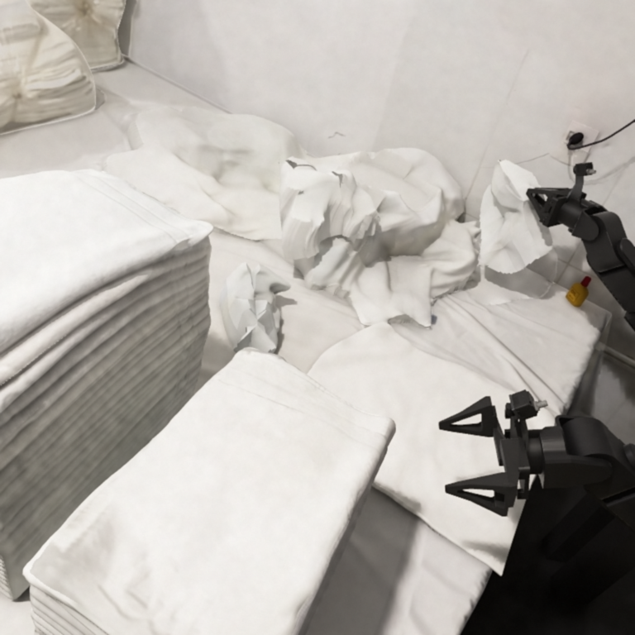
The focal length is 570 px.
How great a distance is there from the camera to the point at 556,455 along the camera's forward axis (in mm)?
695

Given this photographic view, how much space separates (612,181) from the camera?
132.2 cm

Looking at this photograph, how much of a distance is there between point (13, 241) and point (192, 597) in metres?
0.370

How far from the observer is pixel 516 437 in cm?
73.5

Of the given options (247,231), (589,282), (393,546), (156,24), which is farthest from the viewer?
(156,24)

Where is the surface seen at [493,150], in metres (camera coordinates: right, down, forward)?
(0.443, -0.421, 1.446)

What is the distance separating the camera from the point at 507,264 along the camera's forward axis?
53.29 inches

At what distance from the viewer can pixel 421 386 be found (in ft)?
3.616

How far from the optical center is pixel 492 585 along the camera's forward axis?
131.8cm

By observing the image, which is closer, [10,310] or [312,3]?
[10,310]

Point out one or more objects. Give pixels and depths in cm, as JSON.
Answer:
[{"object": "crumpled white towel", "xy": [303, 210], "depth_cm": 115.8}]

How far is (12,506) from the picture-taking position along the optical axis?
0.561 m

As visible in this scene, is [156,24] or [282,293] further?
[156,24]

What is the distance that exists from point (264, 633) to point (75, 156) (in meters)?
1.328

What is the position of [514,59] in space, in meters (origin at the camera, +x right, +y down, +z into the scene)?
(0.455, -0.595, 1.324)

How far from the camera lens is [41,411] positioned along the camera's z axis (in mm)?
531

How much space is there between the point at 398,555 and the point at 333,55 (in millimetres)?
1301

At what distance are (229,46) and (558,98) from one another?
0.997 metres
